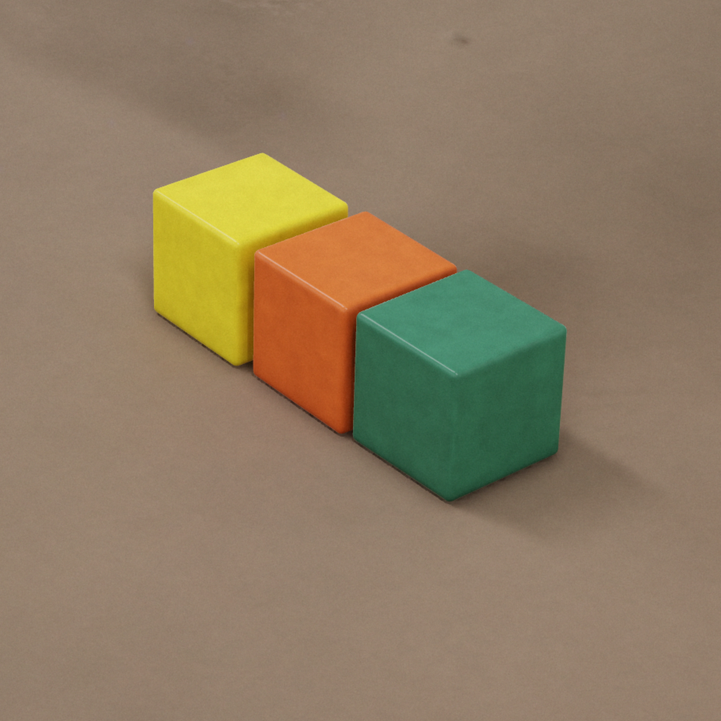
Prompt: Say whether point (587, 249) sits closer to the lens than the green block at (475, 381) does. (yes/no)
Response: No

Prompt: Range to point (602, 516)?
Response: 96.5 cm

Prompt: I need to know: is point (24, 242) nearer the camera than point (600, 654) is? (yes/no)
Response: No

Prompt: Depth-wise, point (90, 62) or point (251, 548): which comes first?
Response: Point (251, 548)

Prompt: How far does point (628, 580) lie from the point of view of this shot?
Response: 93.6 cm

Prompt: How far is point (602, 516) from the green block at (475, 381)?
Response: 6.3 cm

